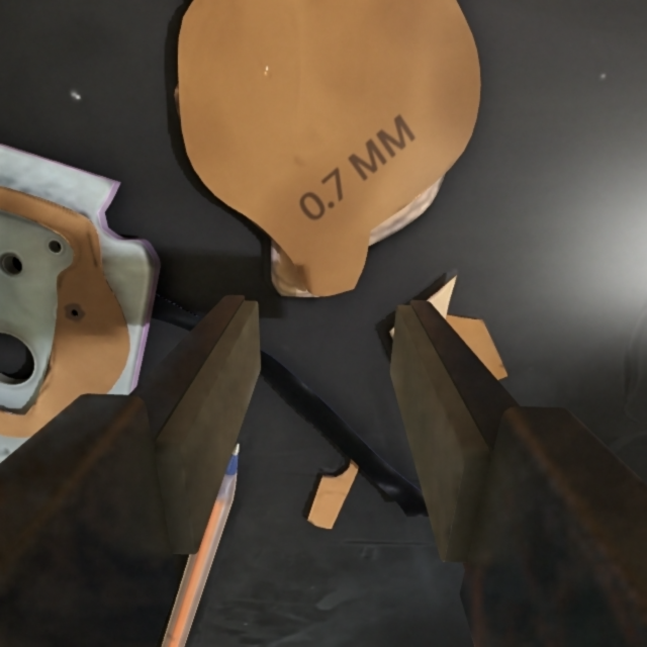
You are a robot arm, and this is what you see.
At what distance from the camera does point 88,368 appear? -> From the look of it, point 88,368 is 11.7 centimeters from the camera.
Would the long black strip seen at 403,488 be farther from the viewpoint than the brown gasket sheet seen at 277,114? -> yes
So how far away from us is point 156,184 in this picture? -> From the lens, point 156,184 is about 10.9 centimeters away.
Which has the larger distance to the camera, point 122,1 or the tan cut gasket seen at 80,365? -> Checking point 122,1 against the tan cut gasket seen at 80,365, the farther from the camera turns out to be the tan cut gasket seen at 80,365.
